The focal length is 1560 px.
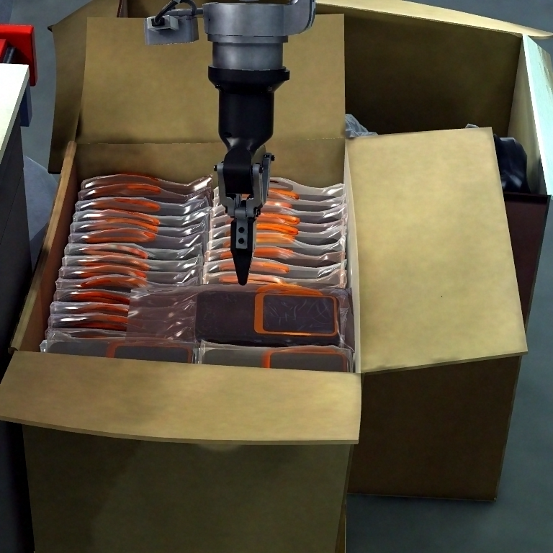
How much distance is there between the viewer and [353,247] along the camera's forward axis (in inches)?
64.13

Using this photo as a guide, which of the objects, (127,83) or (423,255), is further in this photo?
(127,83)

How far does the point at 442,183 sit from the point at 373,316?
21.9 centimetres

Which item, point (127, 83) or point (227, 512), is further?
point (127, 83)

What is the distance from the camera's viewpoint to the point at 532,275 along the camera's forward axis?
6.156 feet

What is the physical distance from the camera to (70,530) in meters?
1.592

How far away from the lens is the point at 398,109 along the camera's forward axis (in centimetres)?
217.7

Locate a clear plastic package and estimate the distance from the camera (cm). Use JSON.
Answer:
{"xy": [162, 322], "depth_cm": 154.3}

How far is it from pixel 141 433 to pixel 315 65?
0.621 metres

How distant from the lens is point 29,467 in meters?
1.538

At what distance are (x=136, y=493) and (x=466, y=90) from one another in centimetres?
85.9

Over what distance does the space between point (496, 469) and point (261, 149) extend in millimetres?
831

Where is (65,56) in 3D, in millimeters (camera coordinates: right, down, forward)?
(-274, -285, 2018)

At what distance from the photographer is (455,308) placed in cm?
150.4

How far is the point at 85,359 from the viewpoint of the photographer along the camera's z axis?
1441mm

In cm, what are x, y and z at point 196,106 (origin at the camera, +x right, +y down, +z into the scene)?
(-9.1, -19.3, 176.5)

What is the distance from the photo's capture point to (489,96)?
7.055 ft

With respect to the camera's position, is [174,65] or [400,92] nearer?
[174,65]
